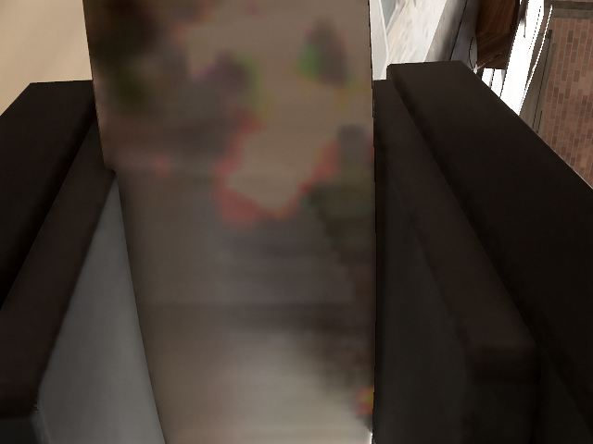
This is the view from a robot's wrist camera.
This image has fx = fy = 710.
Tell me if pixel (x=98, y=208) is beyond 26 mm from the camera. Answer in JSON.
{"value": true}

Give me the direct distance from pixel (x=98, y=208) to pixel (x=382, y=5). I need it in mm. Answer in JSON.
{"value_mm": 345}

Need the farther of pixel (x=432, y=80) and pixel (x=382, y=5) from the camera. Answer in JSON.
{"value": "pixel (x=382, y=5)"}

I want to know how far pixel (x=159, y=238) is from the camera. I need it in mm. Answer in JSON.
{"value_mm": 48}

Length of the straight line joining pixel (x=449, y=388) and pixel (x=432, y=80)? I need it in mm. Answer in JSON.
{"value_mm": 31}

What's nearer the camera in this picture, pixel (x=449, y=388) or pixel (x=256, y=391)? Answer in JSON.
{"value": "pixel (x=449, y=388)"}

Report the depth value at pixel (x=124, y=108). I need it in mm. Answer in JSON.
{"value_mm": 45}

